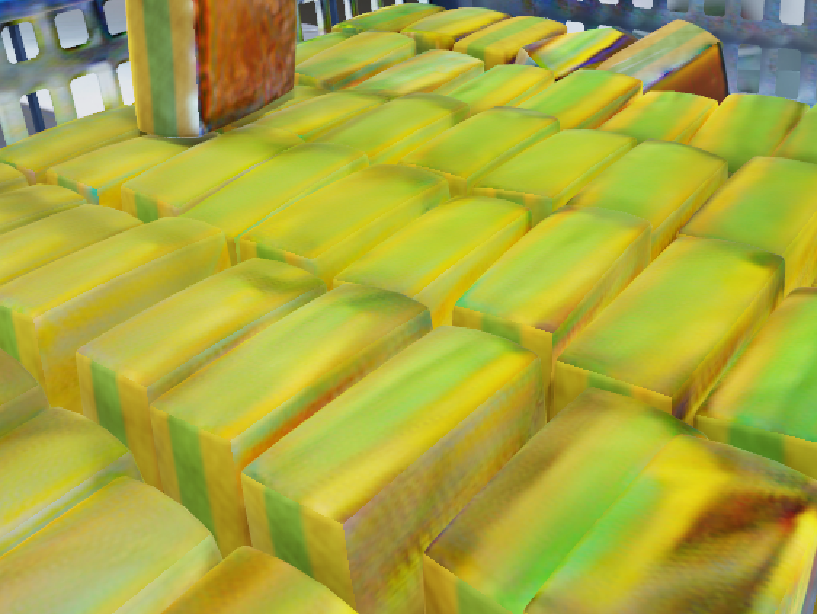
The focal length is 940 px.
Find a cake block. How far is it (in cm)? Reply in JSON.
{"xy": [244, 16], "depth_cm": 39.4}
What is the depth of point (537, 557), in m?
0.186
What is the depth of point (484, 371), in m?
0.235
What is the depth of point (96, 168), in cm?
37.3
